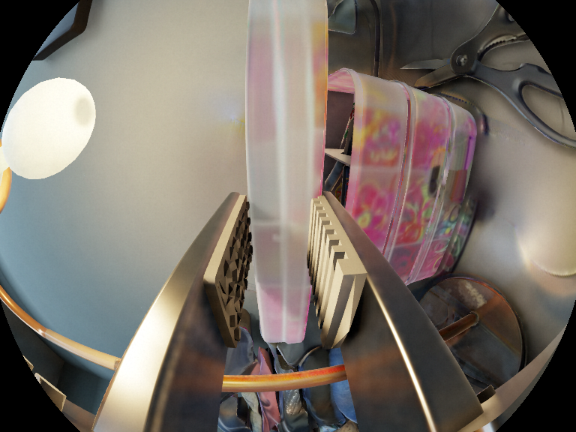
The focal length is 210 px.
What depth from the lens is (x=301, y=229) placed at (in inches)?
2.51

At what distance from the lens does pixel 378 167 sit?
0.107m

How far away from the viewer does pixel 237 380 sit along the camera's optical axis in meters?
0.084

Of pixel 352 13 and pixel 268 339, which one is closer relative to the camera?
pixel 268 339

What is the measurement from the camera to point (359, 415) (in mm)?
23

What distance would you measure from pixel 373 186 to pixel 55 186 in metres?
0.474

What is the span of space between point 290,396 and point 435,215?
26.0cm

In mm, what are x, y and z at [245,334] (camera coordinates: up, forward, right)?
(-148, 225, -53)

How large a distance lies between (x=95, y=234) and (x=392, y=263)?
0.437 meters

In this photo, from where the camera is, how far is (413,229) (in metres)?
0.131

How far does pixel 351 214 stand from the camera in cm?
11.5

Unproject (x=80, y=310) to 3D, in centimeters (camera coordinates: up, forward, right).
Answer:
(-27.9, 33.9, -61.0)

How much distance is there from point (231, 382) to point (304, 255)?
8.5cm

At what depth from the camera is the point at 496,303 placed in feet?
0.283

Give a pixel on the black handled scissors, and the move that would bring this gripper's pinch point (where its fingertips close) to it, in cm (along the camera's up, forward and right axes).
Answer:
[458, 66], offset (12.4, 2.5, 14.0)

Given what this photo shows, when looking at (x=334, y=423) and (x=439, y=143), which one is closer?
(x=439, y=143)

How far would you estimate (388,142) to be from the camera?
0.101 metres

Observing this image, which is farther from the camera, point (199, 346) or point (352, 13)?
point (352, 13)
